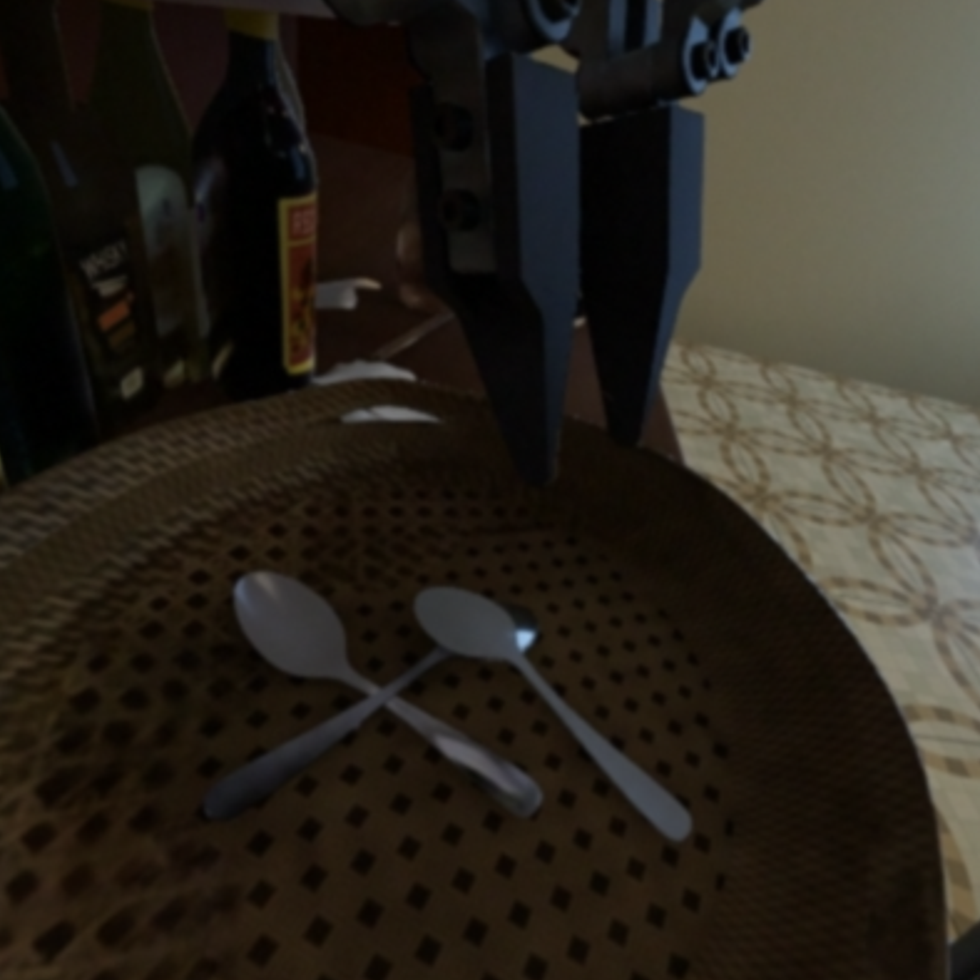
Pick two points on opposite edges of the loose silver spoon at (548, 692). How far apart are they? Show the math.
True span ≈ 18.1 cm
Endpoints: (427, 589), (686, 808)
Apparent span = sqrt((686 - 427)^2 + (808 - 589)^2) = 339 px
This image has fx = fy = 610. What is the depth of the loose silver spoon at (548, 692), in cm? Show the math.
Depth = focal length * true span / apparent span = 610 * 18.1 / 339 = 32.6 cm
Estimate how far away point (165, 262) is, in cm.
43.6
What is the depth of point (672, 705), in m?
0.359
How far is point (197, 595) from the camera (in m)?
0.340
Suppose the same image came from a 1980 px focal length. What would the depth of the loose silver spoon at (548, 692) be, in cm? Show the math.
Depth = focal length * true span / apparent span = 1980 * 18.1 / 339 = 105.7 cm
